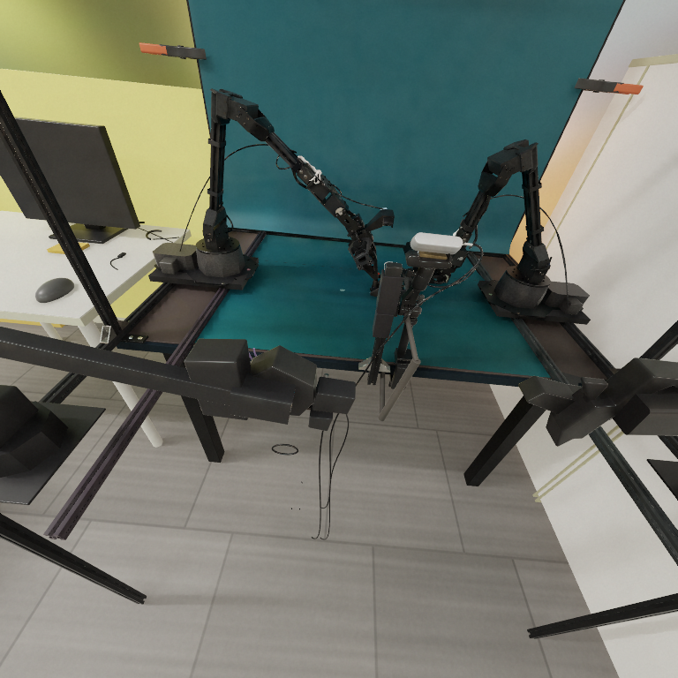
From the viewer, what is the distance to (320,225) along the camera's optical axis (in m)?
1.208

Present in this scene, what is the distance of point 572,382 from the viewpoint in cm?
69.5

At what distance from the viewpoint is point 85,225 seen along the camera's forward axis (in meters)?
1.149

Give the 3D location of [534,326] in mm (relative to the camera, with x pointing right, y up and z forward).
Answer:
(583, 38, 872)

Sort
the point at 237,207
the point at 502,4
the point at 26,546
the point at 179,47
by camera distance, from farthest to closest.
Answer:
the point at 237,207
the point at 179,47
the point at 502,4
the point at 26,546

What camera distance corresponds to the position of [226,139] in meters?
1.046

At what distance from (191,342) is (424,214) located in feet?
3.228

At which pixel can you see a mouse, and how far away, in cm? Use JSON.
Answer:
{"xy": [62, 285], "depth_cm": 82.8}

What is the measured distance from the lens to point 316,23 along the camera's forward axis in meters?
0.850

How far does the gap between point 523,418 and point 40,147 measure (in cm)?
178.0

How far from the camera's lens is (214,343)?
338 mm

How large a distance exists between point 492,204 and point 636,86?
465 millimetres

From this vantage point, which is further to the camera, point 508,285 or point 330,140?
point 330,140

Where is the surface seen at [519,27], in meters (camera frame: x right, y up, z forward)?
(0.514, 0.887, 0.834)

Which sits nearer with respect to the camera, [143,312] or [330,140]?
[143,312]

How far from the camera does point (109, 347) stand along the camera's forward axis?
25.88 inches

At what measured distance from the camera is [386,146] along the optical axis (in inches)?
40.71

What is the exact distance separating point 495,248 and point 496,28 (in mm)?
670
